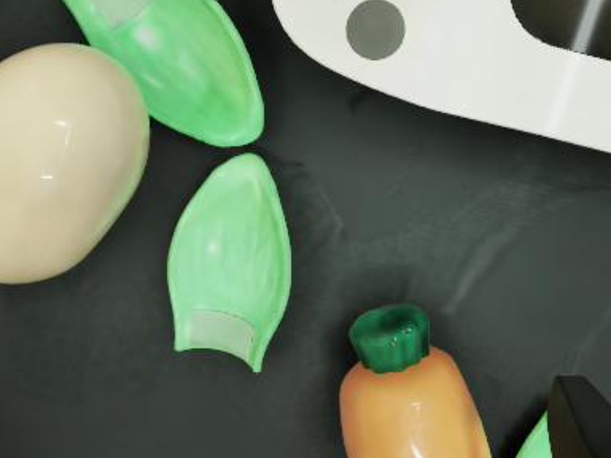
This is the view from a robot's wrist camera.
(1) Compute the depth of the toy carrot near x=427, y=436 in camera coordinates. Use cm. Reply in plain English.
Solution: The toy carrot near x=427, y=436 has a depth from the camera of 20.8 cm.
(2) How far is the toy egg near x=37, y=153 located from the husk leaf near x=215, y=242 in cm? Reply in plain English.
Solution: The real-world distance between the toy egg near x=37, y=153 and the husk leaf near x=215, y=242 is approximately 6.2 cm.
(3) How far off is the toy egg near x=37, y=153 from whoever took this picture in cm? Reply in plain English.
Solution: The estimated depth of the toy egg near x=37, y=153 from the camera is 18.0 cm.
